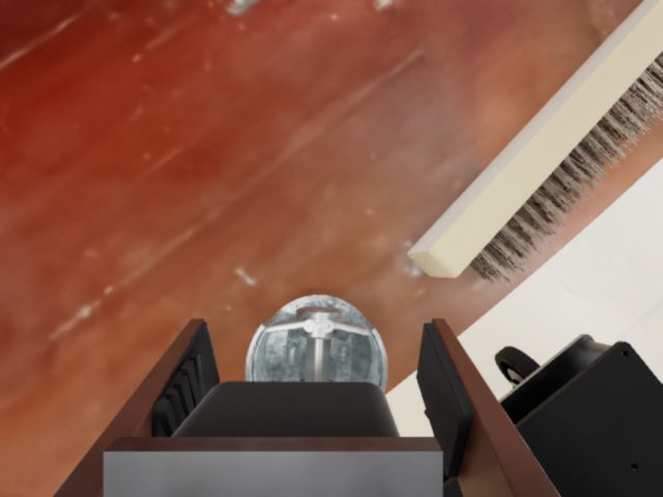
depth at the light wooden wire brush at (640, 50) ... 13.5 cm
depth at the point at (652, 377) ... 59.9 cm
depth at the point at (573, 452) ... 58.3 cm
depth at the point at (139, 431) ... 7.4 cm
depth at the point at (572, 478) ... 57.9 cm
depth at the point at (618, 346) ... 60.4 cm
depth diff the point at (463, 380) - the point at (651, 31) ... -4.9 cm
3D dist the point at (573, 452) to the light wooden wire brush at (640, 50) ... 70.3 cm
